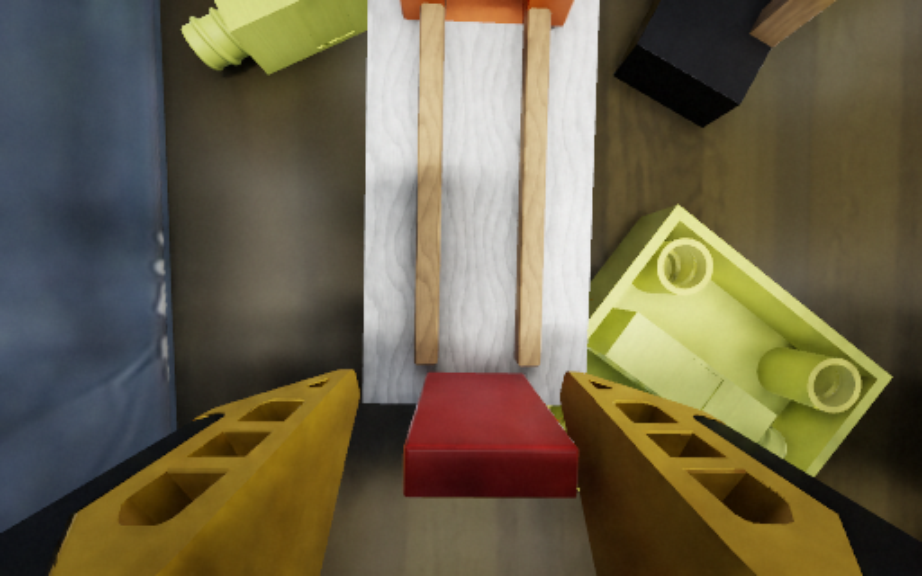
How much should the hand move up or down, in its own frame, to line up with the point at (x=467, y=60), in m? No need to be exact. 0.10m up
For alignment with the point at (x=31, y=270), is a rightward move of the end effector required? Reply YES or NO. NO
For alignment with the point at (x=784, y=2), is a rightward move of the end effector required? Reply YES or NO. YES
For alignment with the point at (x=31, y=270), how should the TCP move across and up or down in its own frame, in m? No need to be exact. 0.18m left, 0.03m up
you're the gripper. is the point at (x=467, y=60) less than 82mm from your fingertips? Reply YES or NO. NO
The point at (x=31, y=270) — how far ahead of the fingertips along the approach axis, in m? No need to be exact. 0.03m
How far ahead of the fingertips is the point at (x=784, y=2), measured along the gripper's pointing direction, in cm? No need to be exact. 12cm
